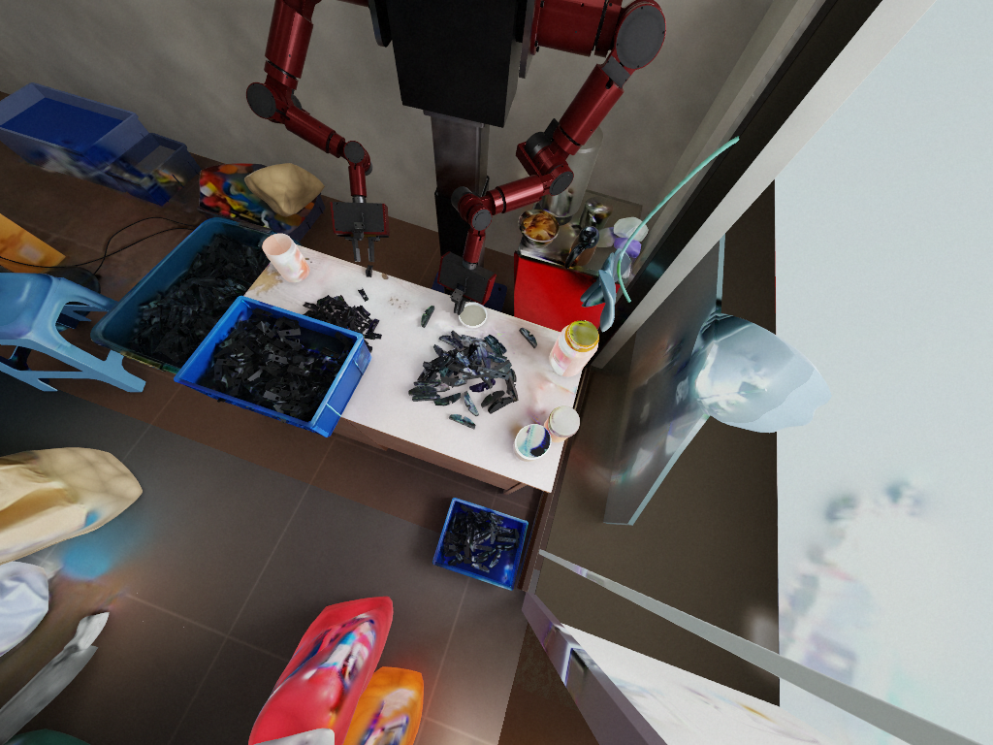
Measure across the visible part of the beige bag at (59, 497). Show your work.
Actual span ≈ 33.1 cm
Edges: (42, 450), (74, 536)
Span in the image = √((74 - 42)² + (536 - 450)²) = 92 px
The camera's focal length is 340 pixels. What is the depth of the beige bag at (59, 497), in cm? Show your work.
Depth = focal length × actual span / span in the image = 340 × 33.1 / 92 = 122.3 cm
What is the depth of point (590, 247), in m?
1.13
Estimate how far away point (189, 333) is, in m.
1.02
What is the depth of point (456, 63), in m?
0.80
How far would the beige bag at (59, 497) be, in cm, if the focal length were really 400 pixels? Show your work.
Depth = focal length × actual span / span in the image = 400 × 33.1 / 92 = 143.9 cm
